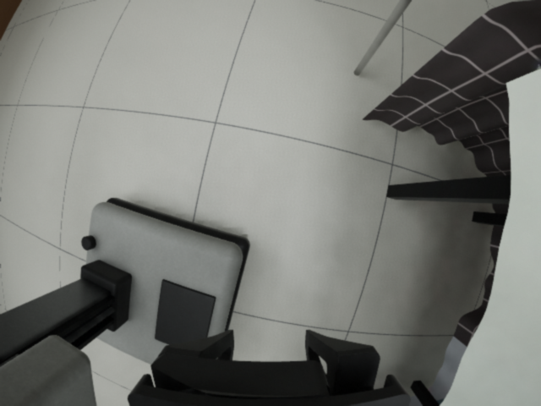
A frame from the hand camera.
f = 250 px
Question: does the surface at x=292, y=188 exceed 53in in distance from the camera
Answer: no

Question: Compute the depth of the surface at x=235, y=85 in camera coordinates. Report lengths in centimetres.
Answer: 77.4cm

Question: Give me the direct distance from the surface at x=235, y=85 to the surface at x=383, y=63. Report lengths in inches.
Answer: 21.4in

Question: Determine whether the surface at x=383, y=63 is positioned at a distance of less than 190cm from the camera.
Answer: yes

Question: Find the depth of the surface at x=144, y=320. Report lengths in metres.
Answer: 0.604m

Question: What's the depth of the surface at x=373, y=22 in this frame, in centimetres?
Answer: 75.8cm

